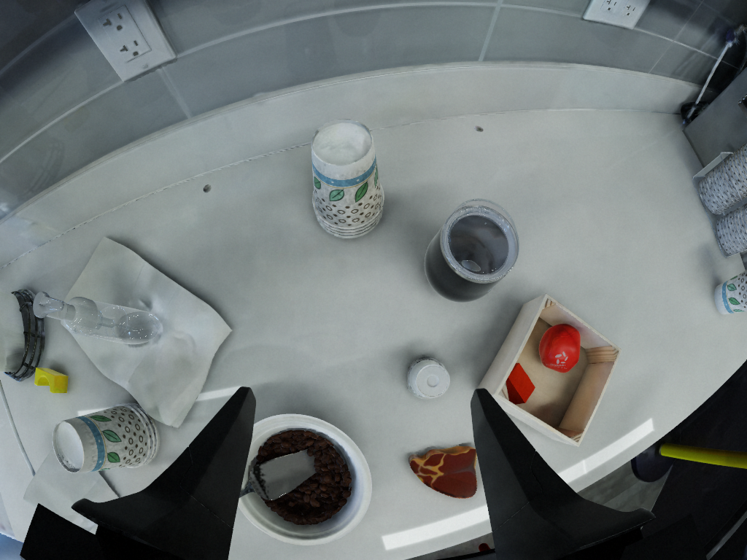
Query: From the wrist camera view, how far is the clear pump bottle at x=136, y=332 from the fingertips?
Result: 373 mm.
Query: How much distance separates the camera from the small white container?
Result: 344 mm.
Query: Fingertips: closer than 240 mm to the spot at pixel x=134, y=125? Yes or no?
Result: No.
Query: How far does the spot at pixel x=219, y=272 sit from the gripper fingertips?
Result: 365 mm.
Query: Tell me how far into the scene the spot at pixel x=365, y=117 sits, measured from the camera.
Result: 455 mm.
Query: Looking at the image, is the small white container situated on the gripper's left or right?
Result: Right.
